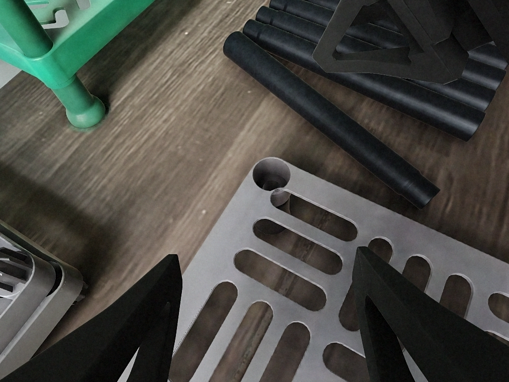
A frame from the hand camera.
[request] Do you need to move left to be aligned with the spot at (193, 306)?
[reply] Yes.
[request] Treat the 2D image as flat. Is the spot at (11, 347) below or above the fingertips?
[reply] Below.
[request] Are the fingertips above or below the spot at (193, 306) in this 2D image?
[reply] Above.
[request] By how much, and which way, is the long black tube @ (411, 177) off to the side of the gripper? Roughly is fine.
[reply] Right: 4 in.
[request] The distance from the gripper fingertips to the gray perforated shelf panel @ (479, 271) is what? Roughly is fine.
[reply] 5 in.
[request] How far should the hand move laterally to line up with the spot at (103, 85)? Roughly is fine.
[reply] Left: 6 in.
